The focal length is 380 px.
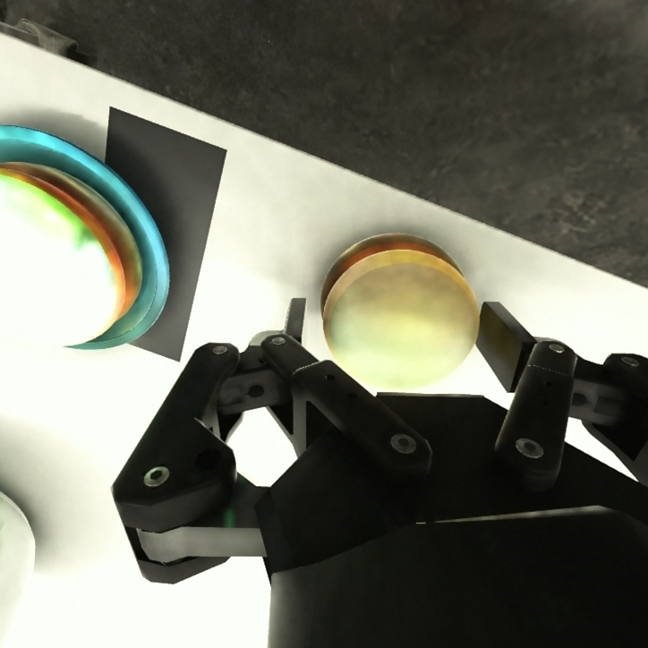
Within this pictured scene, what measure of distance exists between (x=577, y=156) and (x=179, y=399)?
105.9 centimetres

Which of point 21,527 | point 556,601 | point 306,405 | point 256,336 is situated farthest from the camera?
point 21,527

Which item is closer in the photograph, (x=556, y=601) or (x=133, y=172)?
(x=556, y=601)

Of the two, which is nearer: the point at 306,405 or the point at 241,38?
the point at 306,405

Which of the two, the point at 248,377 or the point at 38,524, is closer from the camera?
the point at 248,377

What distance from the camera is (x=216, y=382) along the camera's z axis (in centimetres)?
10.3

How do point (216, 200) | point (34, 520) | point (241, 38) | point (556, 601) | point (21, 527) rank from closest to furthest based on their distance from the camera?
point (556, 601) → point (216, 200) → point (21, 527) → point (34, 520) → point (241, 38)

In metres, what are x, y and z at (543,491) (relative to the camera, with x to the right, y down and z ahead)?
(0.044, 0.033, 0.076)

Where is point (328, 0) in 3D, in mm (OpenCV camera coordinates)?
(9, -645, 737)

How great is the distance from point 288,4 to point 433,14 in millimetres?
291

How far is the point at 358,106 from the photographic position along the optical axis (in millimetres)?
822

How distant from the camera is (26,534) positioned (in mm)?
246

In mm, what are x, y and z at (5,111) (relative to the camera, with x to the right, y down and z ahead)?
(-125, -84, 145)

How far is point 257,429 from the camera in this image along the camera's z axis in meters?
0.22

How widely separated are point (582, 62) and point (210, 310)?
3.256 feet

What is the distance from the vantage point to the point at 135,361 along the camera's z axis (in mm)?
199

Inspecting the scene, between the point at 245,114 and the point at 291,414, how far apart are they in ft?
2.90

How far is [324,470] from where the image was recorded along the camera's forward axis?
0.265ft

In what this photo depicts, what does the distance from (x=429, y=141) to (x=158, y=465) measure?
933 millimetres

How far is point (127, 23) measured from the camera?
762mm

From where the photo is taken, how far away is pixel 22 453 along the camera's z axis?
0.23 metres

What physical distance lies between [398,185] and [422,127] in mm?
131

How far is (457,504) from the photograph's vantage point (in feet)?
0.24
